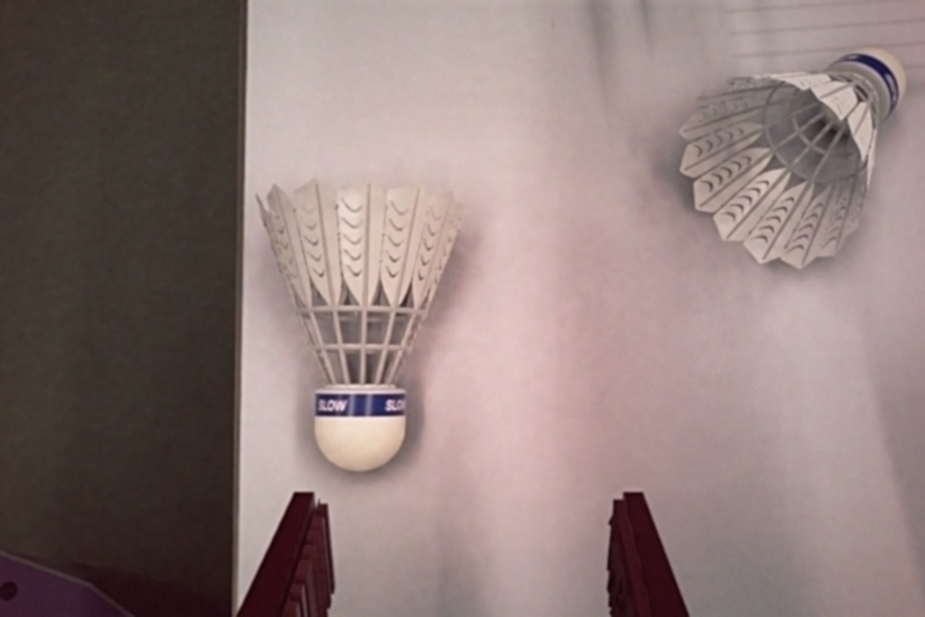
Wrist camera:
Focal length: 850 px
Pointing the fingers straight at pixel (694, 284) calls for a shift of 7.0 centimetres right and 0.6 centimetres up.
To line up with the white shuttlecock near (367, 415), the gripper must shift left.
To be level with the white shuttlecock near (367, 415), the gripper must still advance 6.7 centimetres.
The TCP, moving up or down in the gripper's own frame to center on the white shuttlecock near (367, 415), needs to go 1.1 centimetres down.
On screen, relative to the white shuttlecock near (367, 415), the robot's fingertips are lower.
